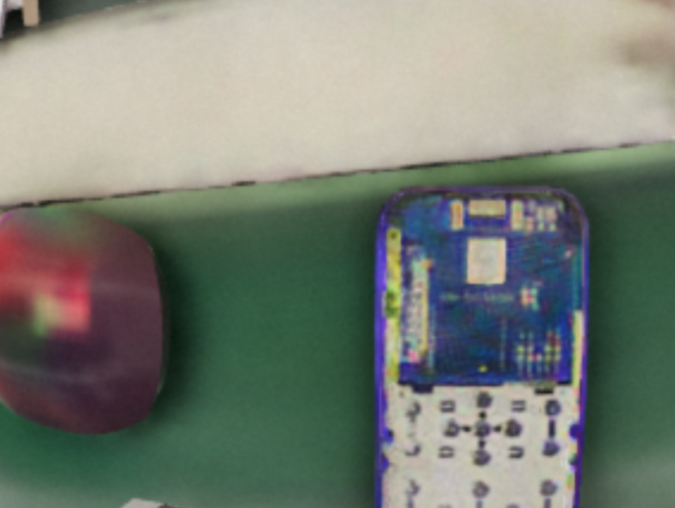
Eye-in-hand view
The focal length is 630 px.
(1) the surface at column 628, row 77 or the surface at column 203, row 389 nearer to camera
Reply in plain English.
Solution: I'd say the surface at column 628, row 77.
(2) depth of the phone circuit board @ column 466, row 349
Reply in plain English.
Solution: 13.9 centimeters, roughly.
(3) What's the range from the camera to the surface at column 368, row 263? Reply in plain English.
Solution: Somewhere near 15.2 centimeters.
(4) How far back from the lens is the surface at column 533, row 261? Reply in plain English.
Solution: Approximately 13.6 centimeters.
